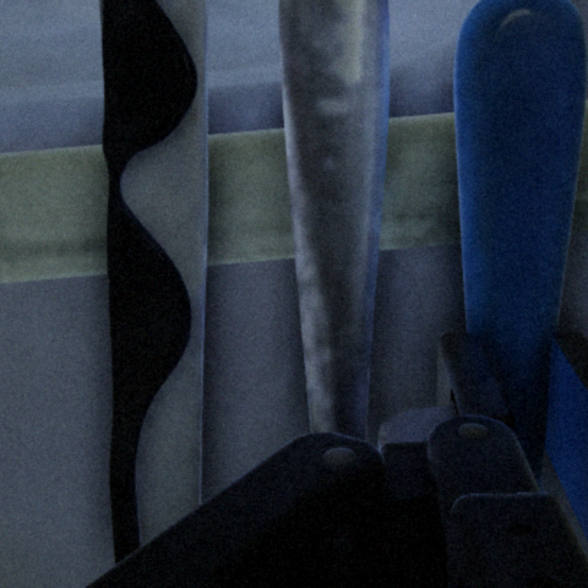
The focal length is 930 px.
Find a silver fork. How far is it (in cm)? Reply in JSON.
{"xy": [337, 63], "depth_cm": 17.0}
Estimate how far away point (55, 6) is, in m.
0.34
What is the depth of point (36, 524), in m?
0.18
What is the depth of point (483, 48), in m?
0.15
